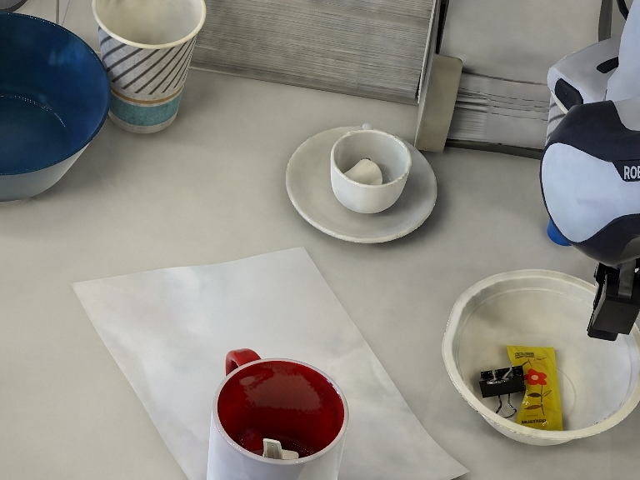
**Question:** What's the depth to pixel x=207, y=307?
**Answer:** Looks like 1.7 m.

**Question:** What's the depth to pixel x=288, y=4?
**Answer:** Looks like 1.8 m.

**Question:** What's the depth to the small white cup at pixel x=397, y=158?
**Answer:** Looks like 1.8 m.

